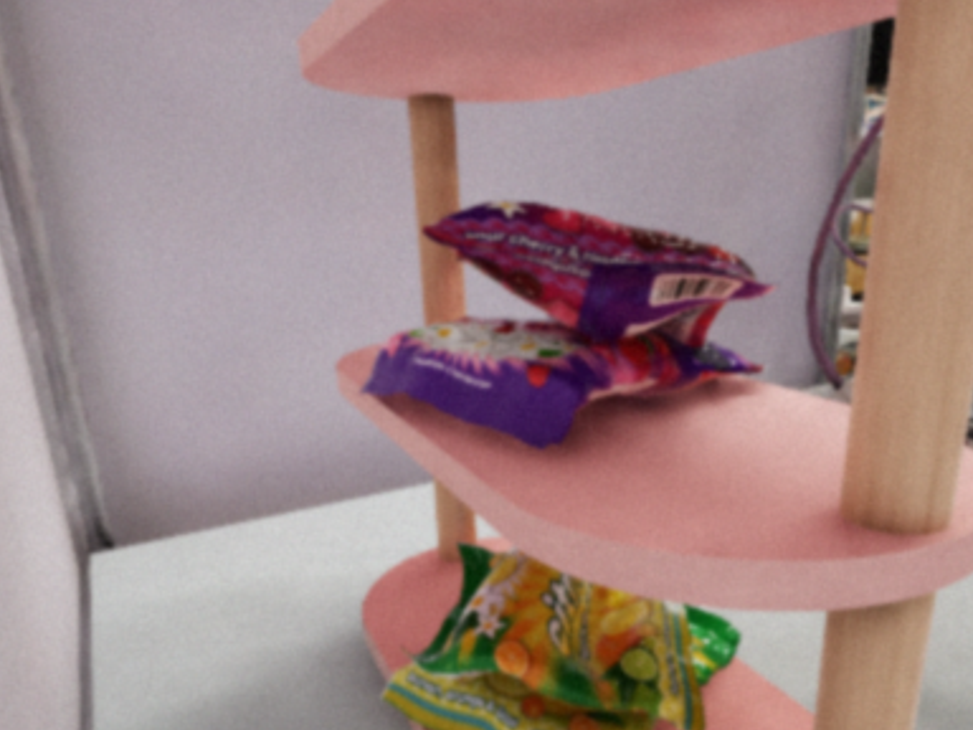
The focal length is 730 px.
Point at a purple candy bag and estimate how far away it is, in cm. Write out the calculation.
Pixel: (589, 259)
Endpoints: (583, 334), (609, 220)
Apparent span = √((609 − 583)² + (334 − 220)²) = 117 px
Actual span ≈ 4.4 cm
Distance = focal length × actual span ÷ apparent span = 730 × 4.4 ÷ 117 = 27.5 cm
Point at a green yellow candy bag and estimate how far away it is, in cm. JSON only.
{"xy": [637, 645], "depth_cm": 35.6}
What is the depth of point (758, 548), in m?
0.193
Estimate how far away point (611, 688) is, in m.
0.338
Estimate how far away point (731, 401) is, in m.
0.339
